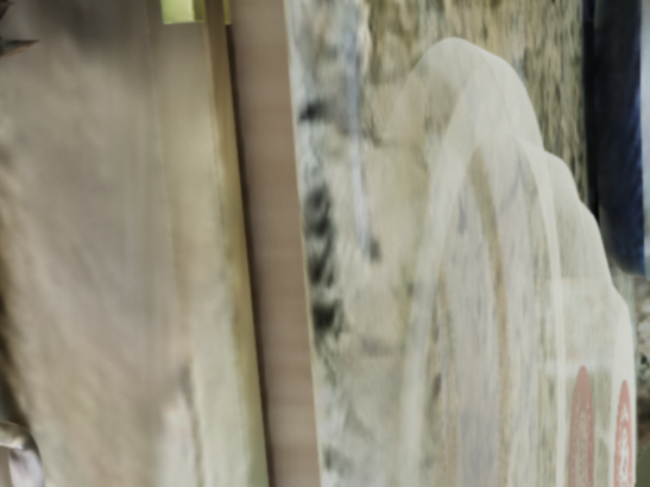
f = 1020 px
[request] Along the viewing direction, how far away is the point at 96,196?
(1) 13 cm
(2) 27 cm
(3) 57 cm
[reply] (2) 27 cm
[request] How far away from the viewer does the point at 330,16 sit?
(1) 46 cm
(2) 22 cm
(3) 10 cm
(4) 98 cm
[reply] (2) 22 cm
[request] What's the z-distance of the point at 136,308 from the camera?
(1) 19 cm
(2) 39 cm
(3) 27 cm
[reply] (3) 27 cm
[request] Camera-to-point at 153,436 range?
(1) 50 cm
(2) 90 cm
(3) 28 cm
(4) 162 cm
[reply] (3) 28 cm
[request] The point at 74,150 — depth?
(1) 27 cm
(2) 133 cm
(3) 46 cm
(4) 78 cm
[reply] (1) 27 cm
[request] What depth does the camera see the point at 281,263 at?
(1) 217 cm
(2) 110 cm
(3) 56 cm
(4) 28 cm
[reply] (4) 28 cm
